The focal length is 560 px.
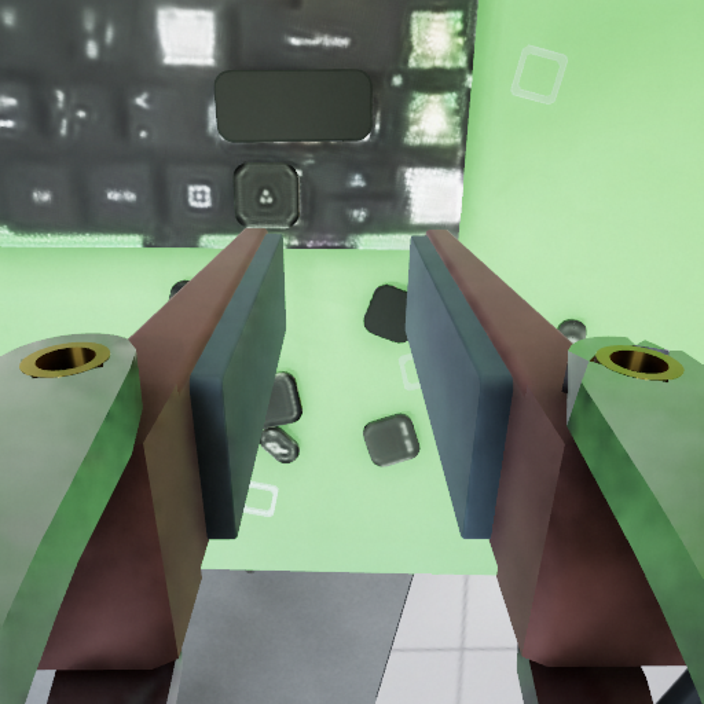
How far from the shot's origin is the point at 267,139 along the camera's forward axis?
144mm

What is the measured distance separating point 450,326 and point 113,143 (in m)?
0.12

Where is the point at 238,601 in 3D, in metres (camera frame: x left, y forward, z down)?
(0.132, 0.657, 0.291)

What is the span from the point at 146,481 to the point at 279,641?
0.72 meters

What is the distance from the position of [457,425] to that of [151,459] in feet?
0.11

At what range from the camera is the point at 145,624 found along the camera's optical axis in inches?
1.79

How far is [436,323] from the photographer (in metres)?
0.08

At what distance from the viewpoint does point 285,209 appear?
0.489 ft

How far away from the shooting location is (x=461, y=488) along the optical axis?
60 mm

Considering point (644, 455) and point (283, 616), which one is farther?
point (283, 616)

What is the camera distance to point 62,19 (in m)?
0.14

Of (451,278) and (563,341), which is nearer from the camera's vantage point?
(563,341)

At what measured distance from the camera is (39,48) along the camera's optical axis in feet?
0.46

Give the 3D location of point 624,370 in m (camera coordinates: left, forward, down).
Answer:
(-0.020, 0.040, 0.001)

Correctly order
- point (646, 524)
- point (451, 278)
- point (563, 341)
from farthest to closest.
point (451, 278) → point (563, 341) → point (646, 524)

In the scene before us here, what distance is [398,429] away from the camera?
0.17m

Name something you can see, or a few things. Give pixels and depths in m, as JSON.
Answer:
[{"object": "small keycap", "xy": [385, 442], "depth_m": 0.174}, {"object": "long black keycap", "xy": [305, 95], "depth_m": 0.142}, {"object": "small dark grey button", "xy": [275, 448], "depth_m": 0.174}]

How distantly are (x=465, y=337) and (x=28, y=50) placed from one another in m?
0.14
